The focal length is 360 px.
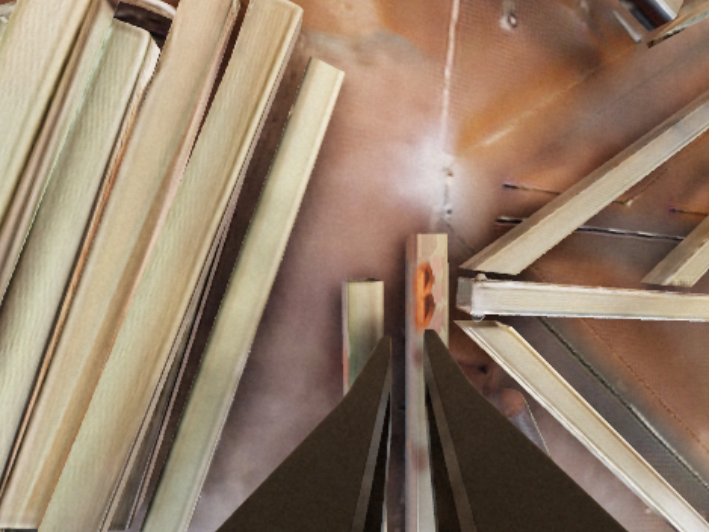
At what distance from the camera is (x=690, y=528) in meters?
0.158

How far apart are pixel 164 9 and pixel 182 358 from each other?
0.100 meters

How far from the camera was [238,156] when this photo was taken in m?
0.097

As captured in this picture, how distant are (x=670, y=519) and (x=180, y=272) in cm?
22.1

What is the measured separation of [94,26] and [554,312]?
0.166 m

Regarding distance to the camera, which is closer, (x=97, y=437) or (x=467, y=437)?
(x=467, y=437)

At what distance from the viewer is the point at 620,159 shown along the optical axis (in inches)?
5.53

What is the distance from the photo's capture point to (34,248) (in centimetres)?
10.1

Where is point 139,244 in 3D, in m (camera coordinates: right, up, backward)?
(-0.055, 0.007, -0.106)

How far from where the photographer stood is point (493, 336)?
13.0 centimetres

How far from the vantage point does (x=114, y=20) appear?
3.90 inches

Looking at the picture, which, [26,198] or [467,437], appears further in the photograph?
[26,198]

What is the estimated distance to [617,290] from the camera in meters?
0.141

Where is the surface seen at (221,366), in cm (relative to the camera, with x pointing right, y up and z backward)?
(-3.6, -2.7, -11.2)

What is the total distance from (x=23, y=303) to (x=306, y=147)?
0.261 ft

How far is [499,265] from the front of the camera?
128mm
